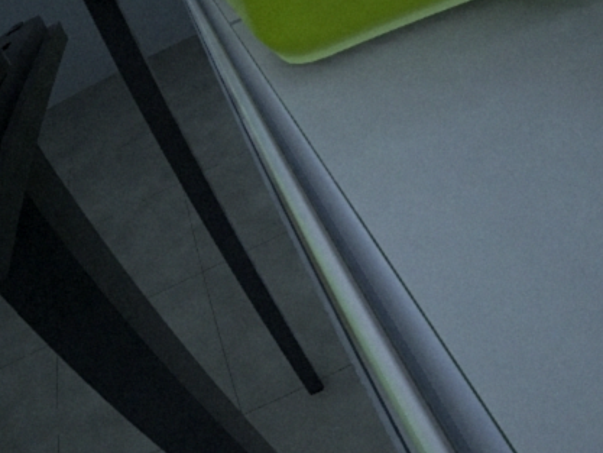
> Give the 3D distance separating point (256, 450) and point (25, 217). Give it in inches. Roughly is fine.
About 10 inches.
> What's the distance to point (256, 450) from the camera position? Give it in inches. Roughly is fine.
It's about 15 inches away.
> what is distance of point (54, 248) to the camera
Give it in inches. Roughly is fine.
Looks like 9 inches.
